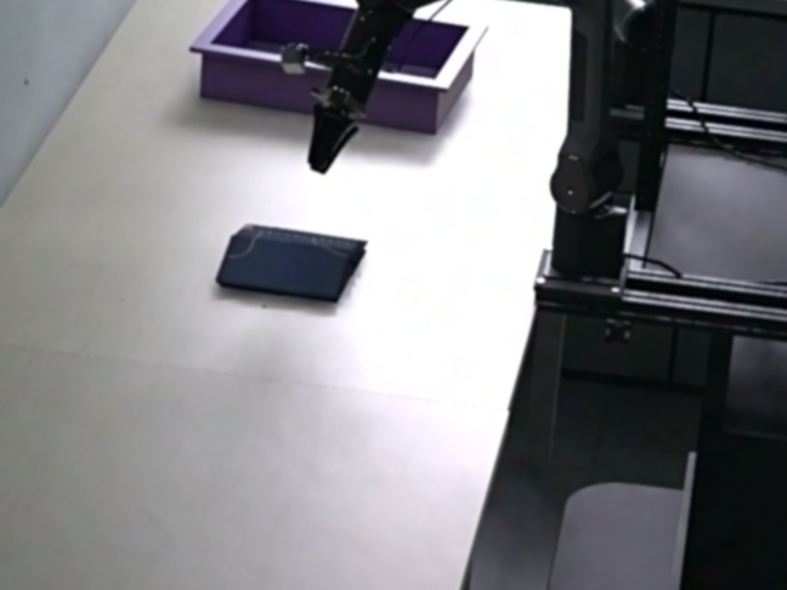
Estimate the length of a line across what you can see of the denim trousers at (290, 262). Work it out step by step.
Real span ≈ 16.2 cm
Edge pixels: (224, 253), (354, 272)
Span in pixels = √((354 − 224)² + (272 − 253)²) = 131 px
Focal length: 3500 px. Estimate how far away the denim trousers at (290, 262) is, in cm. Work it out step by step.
Distance from the camera = focal length × real span ÷ span in pixels = 3500 × 16.2 ÷ 131 = 432.8 cm
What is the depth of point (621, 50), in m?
4.855
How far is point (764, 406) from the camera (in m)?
4.675
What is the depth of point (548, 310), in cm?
436.1
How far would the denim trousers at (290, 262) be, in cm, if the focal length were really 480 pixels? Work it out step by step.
Distance from the camera = focal length × real span ÷ span in pixels = 480 × 16.2 ÷ 131 = 59.4 cm
